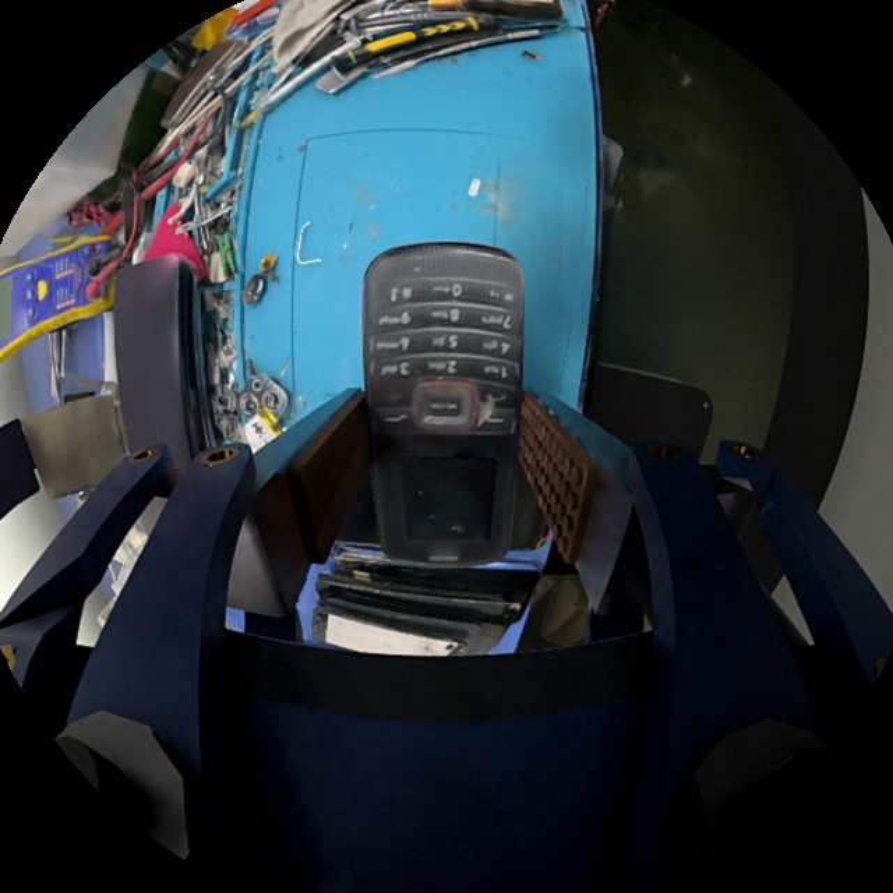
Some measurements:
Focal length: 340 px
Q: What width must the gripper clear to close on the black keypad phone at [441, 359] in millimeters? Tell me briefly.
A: 43 millimeters wide.
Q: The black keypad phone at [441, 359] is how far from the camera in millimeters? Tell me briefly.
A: Somewhere near 86 millimeters.
